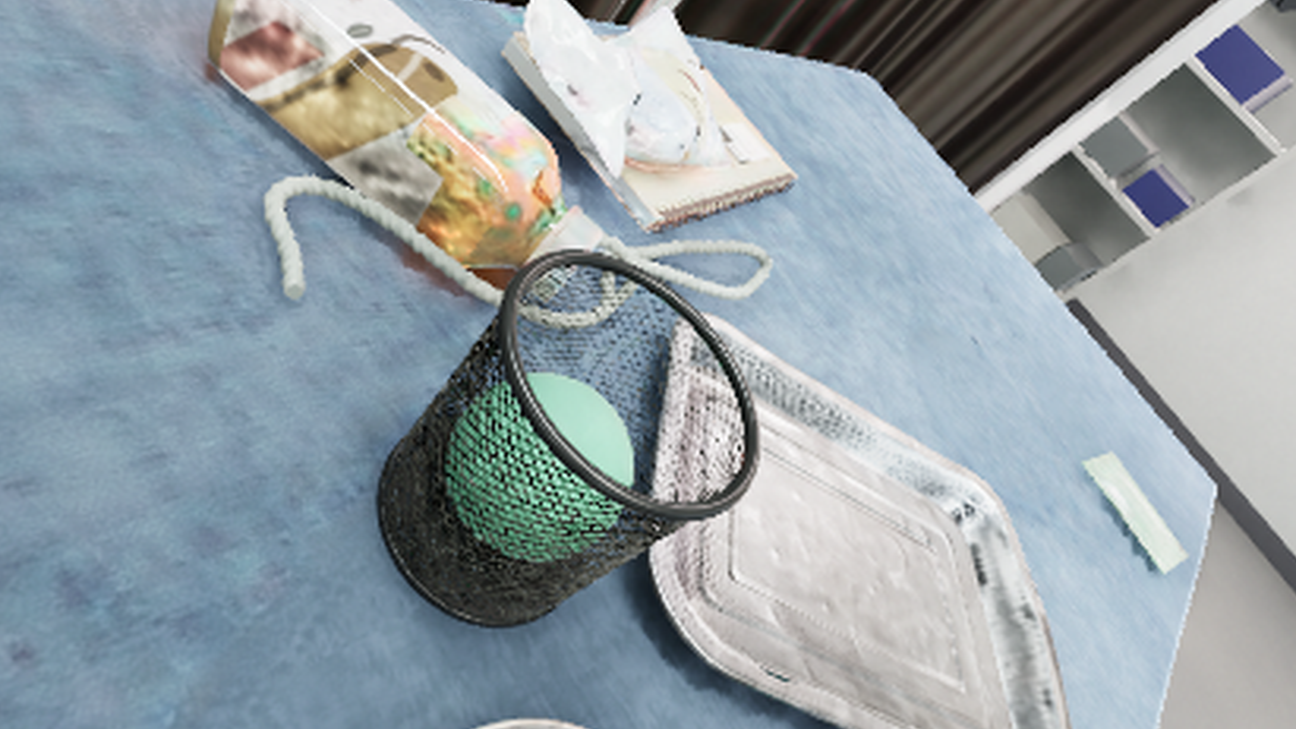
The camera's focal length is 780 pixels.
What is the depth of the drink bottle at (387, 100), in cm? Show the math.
Actual size ≈ 6.9 cm
Opposite edges: (331, 167), (438, 41)
Apparent size = √((438 - 331)² + (167 - 41)²) = 165 px
Depth = focal length · actual size / apparent size = 780 · 6.9 / 165 = 32.6 cm
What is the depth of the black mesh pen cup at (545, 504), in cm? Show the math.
Actual size ≈ 12.5 cm
Opposite edges: (464, 621), (687, 301)
Apparent size = √((687 - 464)² + (621 - 301)²) = 390 px
Depth = focal length · actual size / apparent size = 780 · 12.5 / 390 = 25.0 cm
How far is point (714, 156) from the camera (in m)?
0.52
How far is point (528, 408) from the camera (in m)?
0.19
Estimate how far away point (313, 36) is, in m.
0.30
